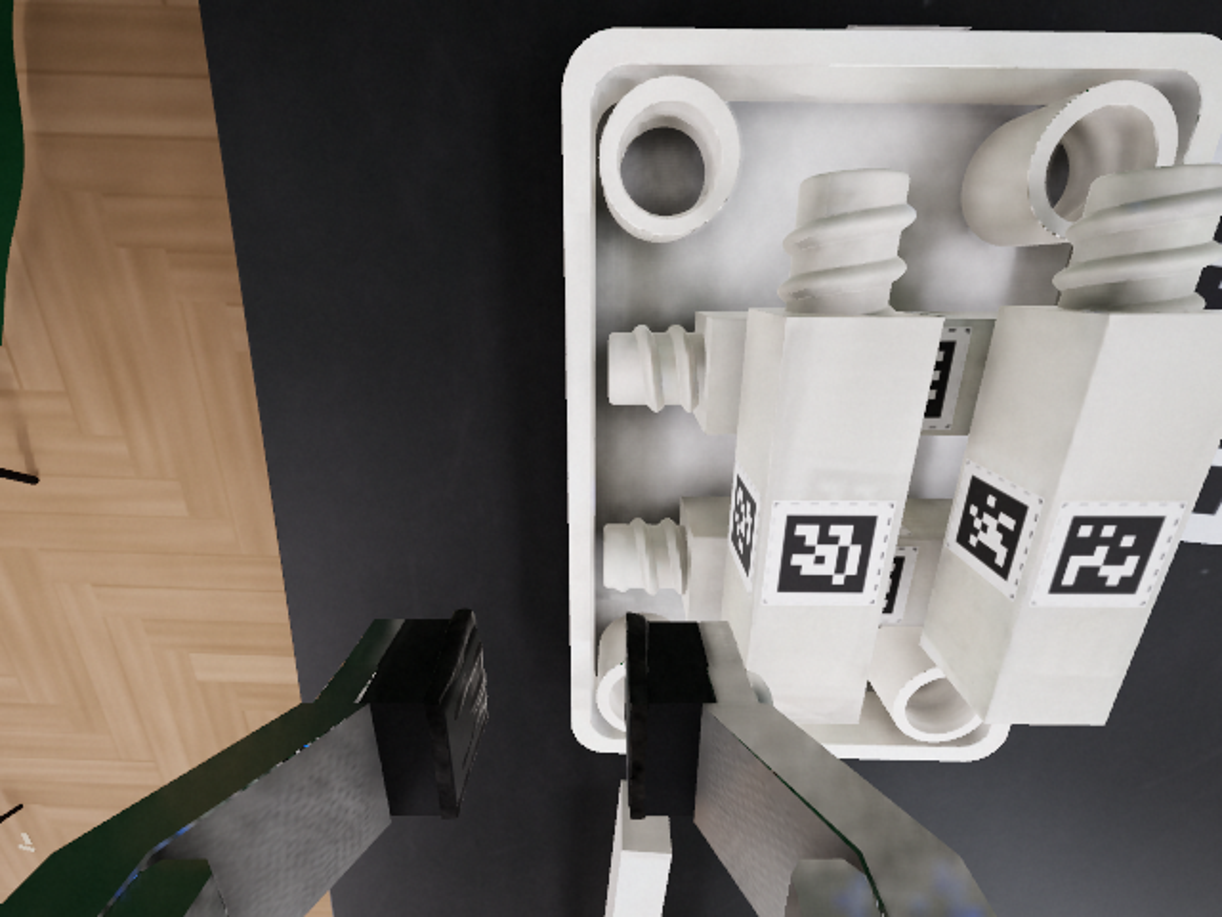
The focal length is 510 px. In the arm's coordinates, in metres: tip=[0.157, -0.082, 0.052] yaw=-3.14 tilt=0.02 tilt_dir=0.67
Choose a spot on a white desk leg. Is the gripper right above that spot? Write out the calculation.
White desk leg: pixel (1058, 619)
Where the gripper would land: (586, 477)
Offset right in the picture ≈ 0.111 m
Offset up in the picture ≈ -0.020 m
Picture right, in the arm's axes = (cos(yaw), sin(yaw)) = (cos(-3.14), sin(-3.14)) = (-1.000, -0.002)
Picture up, in the arm's axes = (-sin(yaw), cos(yaw)) = (0.002, -1.000)
Move = offset right * picture right + offset up * picture up = 0.111 * (-1.000, -0.002) + (-0.020) * (0.002, -1.000) = (-0.111, 0.020) m
Goal = tip + move = (0.157, -0.082) + (-0.111, 0.020) = (0.046, -0.062) m
Distance to move = sqrt((-0.111)^2 + 0.020^2) = 0.113 m
Lined up (within 0.02 m)? 0.113 >= 0.02, so no
